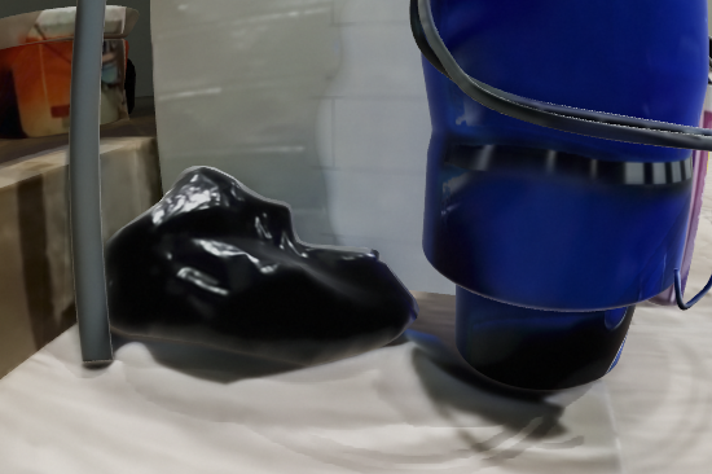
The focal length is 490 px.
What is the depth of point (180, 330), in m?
0.408
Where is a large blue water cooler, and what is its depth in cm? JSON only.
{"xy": [607, 78], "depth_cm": 24.8}
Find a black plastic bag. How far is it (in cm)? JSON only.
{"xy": [215, 279], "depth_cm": 38.3}
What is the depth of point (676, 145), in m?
0.215
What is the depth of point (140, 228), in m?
0.403
